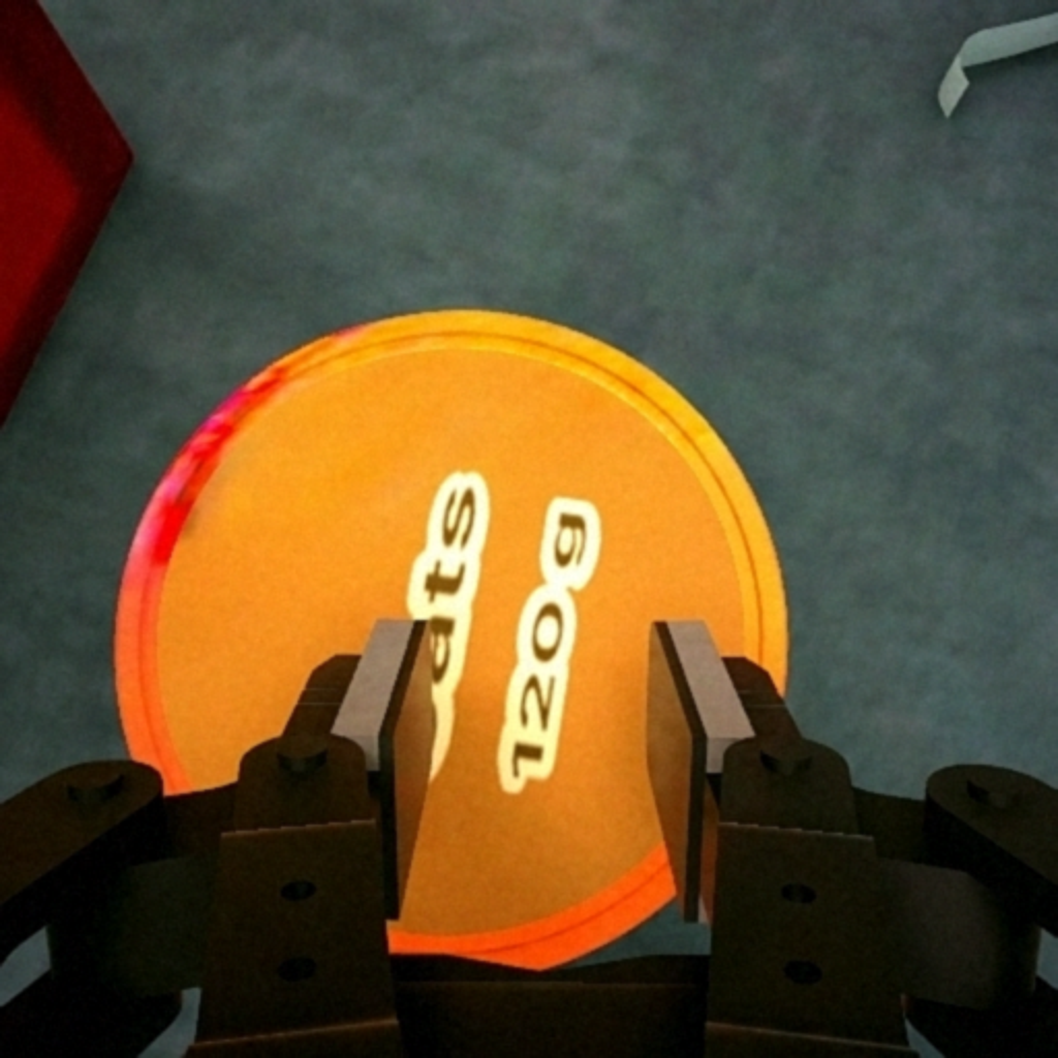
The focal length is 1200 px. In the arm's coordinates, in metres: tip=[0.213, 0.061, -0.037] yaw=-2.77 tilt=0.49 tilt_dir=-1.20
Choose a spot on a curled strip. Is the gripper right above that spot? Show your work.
Curled strip: at (1001, 36)
Where the gripper would land: (538, 716)
Offset right in the image ≈ 0.129 m
Offset up in the image ≈ 0.193 m
Image right, in the arm's axes = (cos(yaw), sin(yaw)) = (cos(-2.77), sin(-2.77)) = (-0.932, -0.363)
Image up, in the arm's axes = (-sin(yaw), cos(yaw)) = (0.363, -0.932)
Move = offset right × image right + offset up × image up = 0.129 × (-0.932, -0.363) + 0.193 × (0.363, -0.932) = (-0.050, -0.227) m
Target = tip + move = (0.213, 0.061) + (-0.050, -0.227) = (0.163, -0.166) m
Distance to move = √((-0.050)² + (-0.227)²) = 0.232 m
Lined up (within 0.02 m)? 0.232 ≥ 0.02, so no
